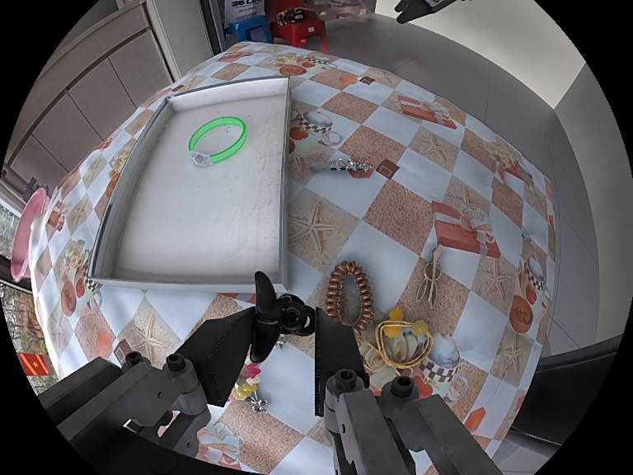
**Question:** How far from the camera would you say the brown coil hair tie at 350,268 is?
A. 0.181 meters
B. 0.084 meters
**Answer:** A

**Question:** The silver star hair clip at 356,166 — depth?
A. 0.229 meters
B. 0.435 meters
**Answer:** A

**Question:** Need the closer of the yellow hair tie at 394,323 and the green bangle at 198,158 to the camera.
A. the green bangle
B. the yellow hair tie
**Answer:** B

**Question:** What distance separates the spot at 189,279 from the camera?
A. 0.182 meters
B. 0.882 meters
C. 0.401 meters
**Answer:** A

